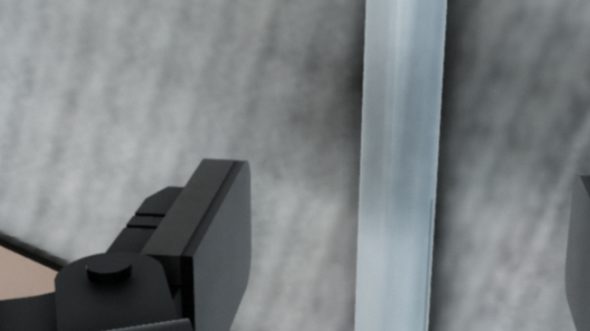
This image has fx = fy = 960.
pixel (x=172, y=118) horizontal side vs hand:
left
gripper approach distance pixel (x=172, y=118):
3 centimetres
